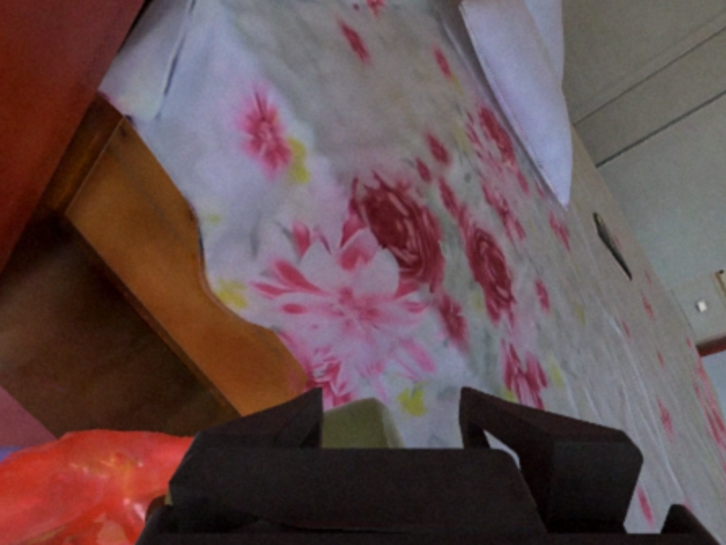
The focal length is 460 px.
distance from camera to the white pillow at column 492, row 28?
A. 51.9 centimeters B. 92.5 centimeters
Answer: B
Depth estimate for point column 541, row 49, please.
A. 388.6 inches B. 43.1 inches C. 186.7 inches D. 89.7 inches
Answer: B
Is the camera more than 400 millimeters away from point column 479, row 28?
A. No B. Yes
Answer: B
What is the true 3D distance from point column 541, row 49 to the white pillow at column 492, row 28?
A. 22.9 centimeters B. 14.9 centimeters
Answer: A
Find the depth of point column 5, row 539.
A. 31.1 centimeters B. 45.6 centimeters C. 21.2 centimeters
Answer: A
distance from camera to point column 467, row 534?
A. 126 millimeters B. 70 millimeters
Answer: B
